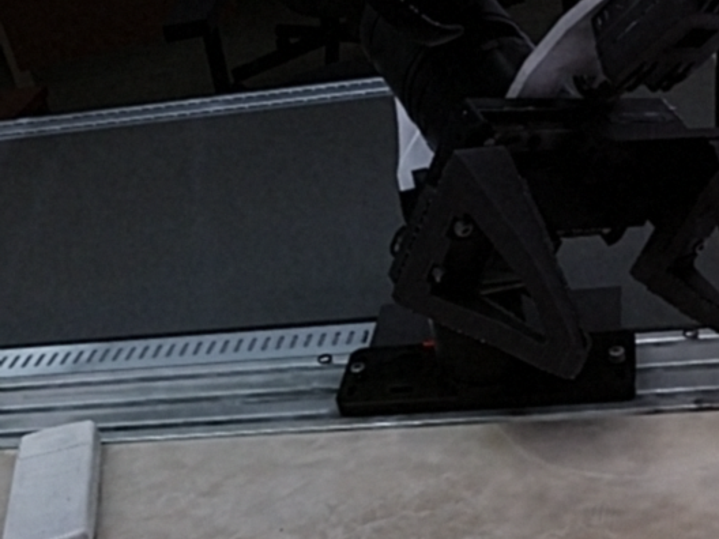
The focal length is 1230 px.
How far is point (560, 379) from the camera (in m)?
0.807
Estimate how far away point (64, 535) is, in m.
0.746
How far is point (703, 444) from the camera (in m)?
0.745
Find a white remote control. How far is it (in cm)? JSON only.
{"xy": [30, 538], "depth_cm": 74.9}
